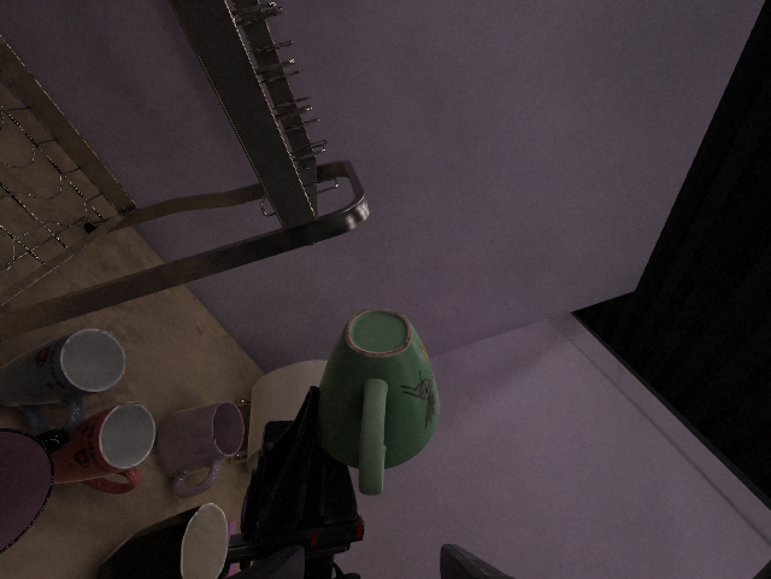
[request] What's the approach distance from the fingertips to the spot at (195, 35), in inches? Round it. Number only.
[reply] 5
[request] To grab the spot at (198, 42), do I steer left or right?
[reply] left
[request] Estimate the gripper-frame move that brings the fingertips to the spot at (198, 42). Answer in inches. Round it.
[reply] 4 left, 8 up, 5 forward
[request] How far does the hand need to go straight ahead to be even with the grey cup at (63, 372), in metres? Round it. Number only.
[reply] 0.18
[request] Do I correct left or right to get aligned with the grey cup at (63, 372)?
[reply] left
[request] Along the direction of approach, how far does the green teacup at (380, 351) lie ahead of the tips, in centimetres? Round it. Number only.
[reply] 7
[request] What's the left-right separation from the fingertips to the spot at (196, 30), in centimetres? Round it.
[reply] 11 left
